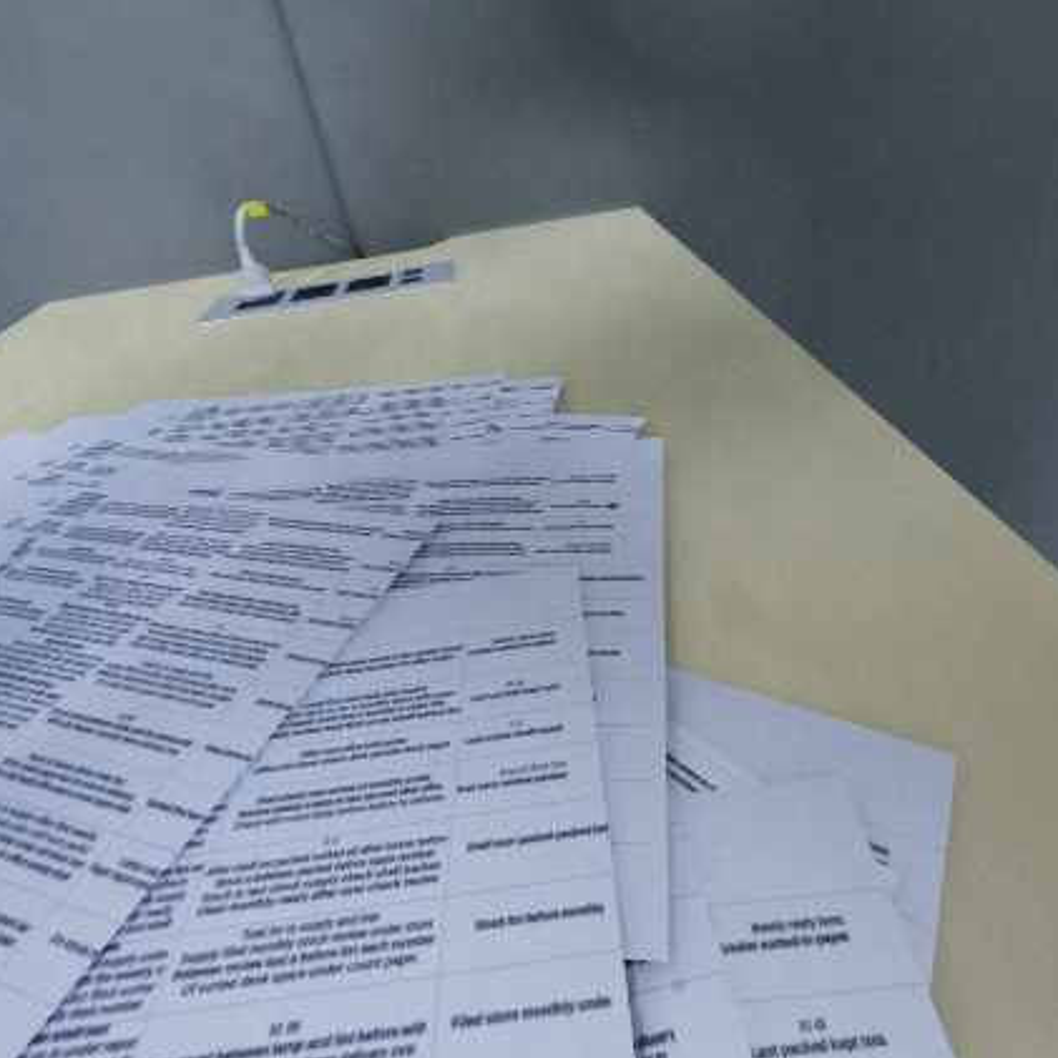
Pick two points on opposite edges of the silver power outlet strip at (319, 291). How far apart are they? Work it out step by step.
Physical span ≈ 21.2 cm
Edges: (206, 311), (454, 269)
Span in pixels = √((454 - 206)² + (311 - 269)²) = 252 px
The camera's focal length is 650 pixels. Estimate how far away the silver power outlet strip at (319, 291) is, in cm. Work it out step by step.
Distance from the camera = focal length × physical span / span in pixels = 650 × 21.2 / 252 = 54.7 cm
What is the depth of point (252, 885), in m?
0.14
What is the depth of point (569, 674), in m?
0.18
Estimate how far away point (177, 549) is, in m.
0.25
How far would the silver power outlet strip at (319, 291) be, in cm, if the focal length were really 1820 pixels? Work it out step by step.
Distance from the camera = focal length × physical span / span in pixels = 1820 × 21.2 / 252 = 153.1 cm
